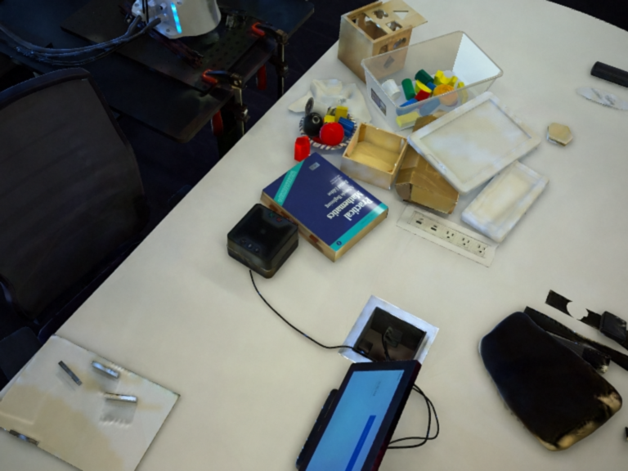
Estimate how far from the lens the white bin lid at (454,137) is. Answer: approx. 150 cm
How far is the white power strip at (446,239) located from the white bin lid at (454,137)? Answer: approx. 28 cm
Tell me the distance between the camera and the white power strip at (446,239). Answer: approx. 139 cm
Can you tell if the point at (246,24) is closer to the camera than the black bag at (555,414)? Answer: no
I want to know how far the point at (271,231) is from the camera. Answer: approx. 129 cm
